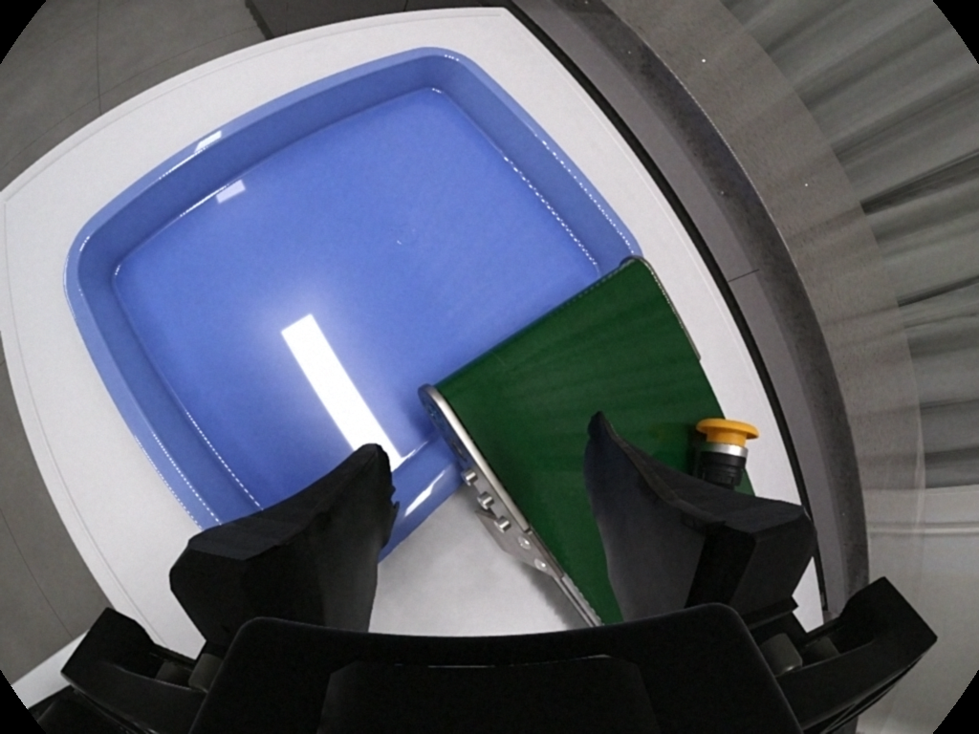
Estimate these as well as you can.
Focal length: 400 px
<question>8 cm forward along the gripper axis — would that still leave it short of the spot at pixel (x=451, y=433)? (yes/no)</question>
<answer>no</answer>
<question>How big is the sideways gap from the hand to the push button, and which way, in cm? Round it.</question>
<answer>12 cm right</answer>
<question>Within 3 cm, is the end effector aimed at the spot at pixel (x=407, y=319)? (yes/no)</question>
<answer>no</answer>
